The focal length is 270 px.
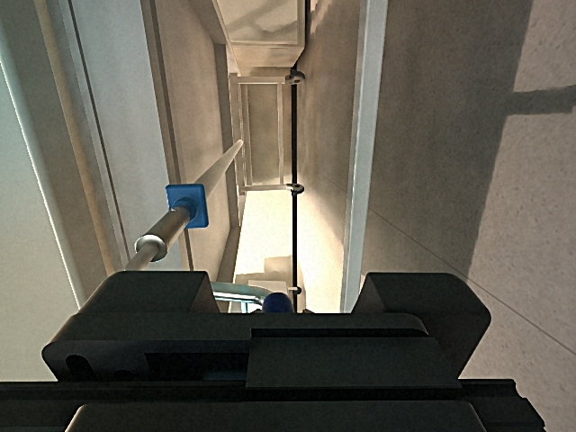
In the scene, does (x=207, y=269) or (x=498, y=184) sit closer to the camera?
(x=498, y=184)

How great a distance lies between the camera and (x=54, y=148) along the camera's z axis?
0.245m

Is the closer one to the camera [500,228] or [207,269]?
[500,228]

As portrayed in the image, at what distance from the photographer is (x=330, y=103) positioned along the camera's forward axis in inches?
47.06

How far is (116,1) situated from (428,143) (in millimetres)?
514

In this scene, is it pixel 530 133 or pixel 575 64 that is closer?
pixel 575 64

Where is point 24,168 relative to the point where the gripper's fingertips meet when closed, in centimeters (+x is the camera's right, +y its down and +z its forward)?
(-22.4, -10.0, 7.4)

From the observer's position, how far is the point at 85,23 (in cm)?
25.5

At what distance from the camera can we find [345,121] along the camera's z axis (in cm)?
101.0

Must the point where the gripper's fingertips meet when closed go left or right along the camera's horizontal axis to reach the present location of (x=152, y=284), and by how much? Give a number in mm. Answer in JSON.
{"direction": "left", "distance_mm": 20}

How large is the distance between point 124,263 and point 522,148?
0.515 metres

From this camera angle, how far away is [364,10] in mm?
349

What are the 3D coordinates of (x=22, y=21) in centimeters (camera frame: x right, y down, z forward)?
(-21.5, -15.8, 21.7)

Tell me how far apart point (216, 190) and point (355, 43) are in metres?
0.687

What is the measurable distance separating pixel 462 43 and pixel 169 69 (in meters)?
0.449

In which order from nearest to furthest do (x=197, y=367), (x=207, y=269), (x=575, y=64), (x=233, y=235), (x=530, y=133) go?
(x=197, y=367) < (x=575, y=64) < (x=530, y=133) < (x=207, y=269) < (x=233, y=235)

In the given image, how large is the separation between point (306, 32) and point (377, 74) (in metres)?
1.603

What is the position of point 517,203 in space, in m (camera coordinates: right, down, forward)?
(0.296, -0.016, 0.345)

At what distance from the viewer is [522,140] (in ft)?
1.099

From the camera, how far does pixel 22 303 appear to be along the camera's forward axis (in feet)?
0.897

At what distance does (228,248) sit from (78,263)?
88.4 cm

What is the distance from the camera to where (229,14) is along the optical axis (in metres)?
1.475

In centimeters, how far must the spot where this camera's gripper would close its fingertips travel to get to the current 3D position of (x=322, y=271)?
140.3

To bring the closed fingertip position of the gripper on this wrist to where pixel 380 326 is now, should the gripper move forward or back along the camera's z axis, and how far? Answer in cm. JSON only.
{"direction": "back", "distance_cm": 11.8}

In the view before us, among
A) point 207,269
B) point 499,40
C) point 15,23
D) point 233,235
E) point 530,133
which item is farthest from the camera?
point 233,235

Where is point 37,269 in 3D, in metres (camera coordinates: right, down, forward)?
(-0.247, 0.053, 0.263)

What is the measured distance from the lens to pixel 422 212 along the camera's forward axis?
1.806 feet
